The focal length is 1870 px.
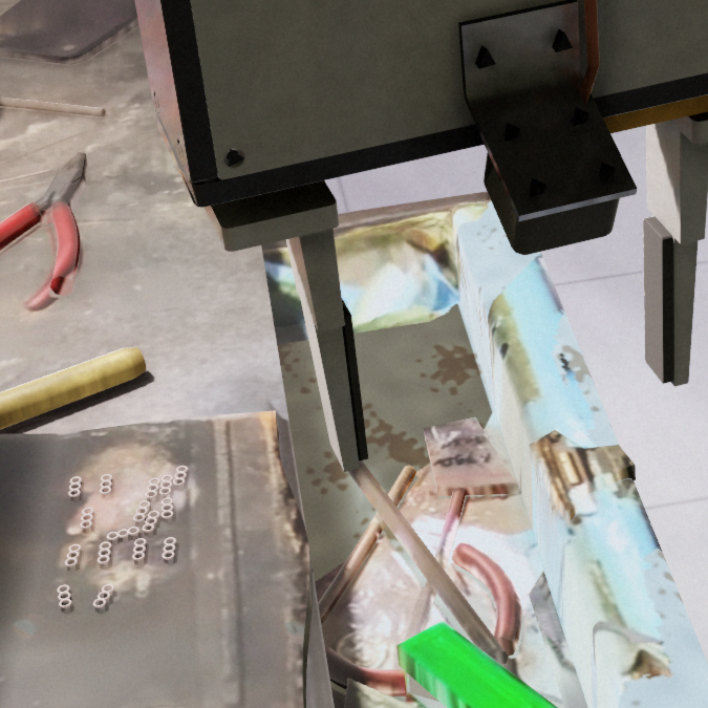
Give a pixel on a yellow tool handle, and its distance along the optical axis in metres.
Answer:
[123,370], 0.708 metres

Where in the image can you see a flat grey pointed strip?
(558,662)

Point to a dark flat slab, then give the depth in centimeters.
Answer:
(81, 26), 99.5 centimeters

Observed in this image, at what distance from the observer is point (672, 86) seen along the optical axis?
0.429 meters

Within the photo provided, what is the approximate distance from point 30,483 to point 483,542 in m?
0.191

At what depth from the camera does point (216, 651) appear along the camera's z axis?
0.564 m

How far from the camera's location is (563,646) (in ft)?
2.221

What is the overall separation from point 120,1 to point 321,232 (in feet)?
2.022

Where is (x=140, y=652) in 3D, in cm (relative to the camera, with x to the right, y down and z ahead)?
(-6.4, 9.0, 56.4)

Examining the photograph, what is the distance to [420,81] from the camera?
0.410 metres

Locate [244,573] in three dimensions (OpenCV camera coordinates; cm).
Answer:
(-3.5, 7.0, 59.5)

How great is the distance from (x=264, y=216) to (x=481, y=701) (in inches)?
10.49

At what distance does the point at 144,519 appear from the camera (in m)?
0.616

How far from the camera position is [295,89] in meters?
0.403

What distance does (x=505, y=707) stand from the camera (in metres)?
0.630

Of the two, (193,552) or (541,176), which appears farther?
(193,552)

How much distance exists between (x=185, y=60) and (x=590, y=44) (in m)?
0.089

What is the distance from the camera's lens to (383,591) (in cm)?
71.8

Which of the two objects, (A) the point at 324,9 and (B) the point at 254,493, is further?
(B) the point at 254,493

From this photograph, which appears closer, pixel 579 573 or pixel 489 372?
pixel 579 573

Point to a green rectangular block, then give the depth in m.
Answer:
(463, 676), 0.644 m
